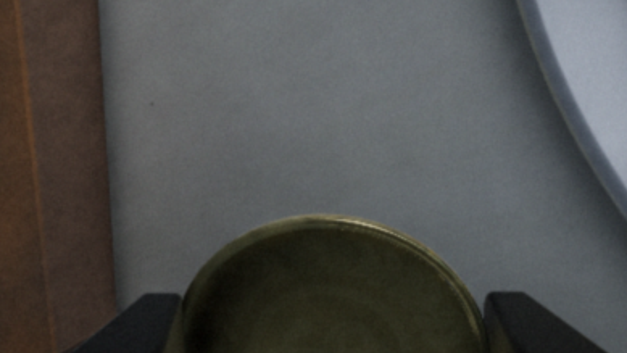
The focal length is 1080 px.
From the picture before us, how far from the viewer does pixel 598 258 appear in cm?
22.2

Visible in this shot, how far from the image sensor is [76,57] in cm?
31.8

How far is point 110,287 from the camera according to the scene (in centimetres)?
37.3

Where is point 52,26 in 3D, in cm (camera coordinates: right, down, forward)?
(-7.4, -4.3, 30.6)

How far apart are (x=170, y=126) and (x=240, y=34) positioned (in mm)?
51

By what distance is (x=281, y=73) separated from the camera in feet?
0.889

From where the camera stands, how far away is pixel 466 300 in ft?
0.362

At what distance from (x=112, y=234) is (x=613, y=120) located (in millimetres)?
213

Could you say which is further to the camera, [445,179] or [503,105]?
[445,179]

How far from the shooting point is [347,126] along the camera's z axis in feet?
0.856

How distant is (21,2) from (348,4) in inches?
4.00

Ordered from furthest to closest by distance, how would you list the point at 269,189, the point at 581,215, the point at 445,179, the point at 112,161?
1. the point at 112,161
2. the point at 269,189
3. the point at 445,179
4. the point at 581,215

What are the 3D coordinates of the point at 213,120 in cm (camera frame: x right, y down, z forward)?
(-2.8, -1.6, 29.9)

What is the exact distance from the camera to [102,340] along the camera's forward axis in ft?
0.335

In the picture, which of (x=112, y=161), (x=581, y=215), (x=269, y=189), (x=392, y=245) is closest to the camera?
(x=392, y=245)

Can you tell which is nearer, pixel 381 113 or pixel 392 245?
pixel 392 245

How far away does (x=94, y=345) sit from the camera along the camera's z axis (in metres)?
0.101

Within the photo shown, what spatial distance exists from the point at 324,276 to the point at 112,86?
231mm

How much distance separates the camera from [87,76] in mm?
324

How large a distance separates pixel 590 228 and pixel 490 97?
34 millimetres

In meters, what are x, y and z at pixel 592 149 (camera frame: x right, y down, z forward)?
(0.049, -0.005, 0.190)

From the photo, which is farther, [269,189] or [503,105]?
[269,189]

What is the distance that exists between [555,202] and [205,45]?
110 mm
